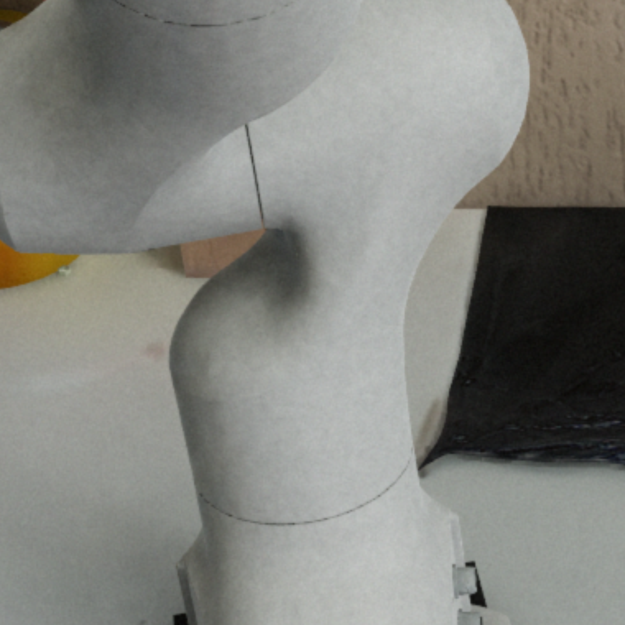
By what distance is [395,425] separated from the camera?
0.961 m

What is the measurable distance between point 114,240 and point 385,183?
0.392ft

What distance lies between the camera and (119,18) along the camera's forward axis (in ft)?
2.352

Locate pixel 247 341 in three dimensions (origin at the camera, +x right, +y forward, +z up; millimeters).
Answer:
(-29, 921, -13)

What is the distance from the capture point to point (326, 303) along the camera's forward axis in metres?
0.897

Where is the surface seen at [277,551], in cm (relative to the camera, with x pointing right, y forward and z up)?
(-1.7, 96.4, -11.4)

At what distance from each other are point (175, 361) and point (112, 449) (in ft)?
1.228

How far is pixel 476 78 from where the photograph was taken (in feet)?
2.814

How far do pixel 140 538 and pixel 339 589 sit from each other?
29.2 centimetres

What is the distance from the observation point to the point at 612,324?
135.0 centimetres

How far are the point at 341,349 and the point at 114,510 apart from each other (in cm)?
38.8

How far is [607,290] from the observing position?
138.7 cm

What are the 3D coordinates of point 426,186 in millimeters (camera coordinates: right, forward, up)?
(50, 878, 55)

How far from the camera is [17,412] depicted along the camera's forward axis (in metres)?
1.369

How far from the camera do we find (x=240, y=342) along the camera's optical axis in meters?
0.922

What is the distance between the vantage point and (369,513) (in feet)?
3.162
